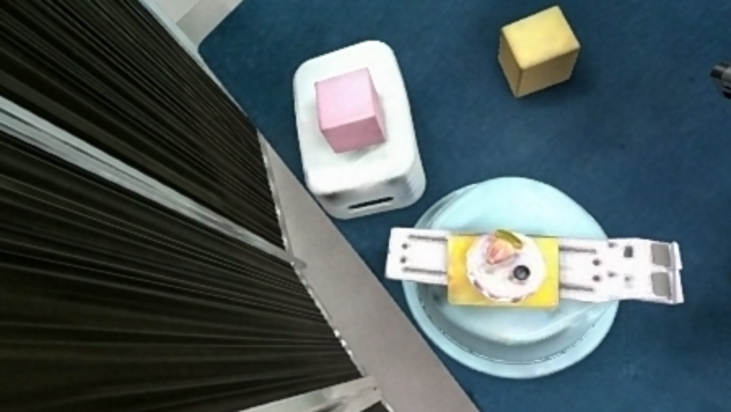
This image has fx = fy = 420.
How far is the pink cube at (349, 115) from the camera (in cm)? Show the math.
Real size ≈ 9.4 cm
Opposite edges: (340, 75), (357, 148)
Apparent size = √((357 - 340)² + (148 - 75)²) = 75 px
Depth = focal length · real size / apparent size = 420 · 9.4 / 75 = 52.6 cm
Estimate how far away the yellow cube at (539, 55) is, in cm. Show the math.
Real size ≈ 9.5 cm
Opposite edges: (525, 18), (551, 84)
Apparent size = √((551 - 525)² + (84 - 18)²) = 71 px
Depth = focal length · real size / apparent size = 420 · 9.5 / 71 = 56.2 cm
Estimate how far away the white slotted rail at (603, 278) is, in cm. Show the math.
Real size ≈ 6.3 cm
Opposite edges: (603, 302), (605, 239)
Apparent size = √((605 - 603)² + (302 - 239)²) = 63 px
Depth = focal length · real size / apparent size = 420 · 6.3 / 63 = 42.0 cm
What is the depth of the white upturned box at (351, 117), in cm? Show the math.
Real size ≈ 24.2 cm
Opposite edges: (337, 50), (372, 213)
Apparent size = √((372 - 337)² + (213 - 50)²) = 167 px
Depth = focal length · real size / apparent size = 420 · 24.2 / 167 = 60.9 cm
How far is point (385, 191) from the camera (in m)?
0.57
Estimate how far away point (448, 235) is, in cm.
47.6
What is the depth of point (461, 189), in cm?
59.5
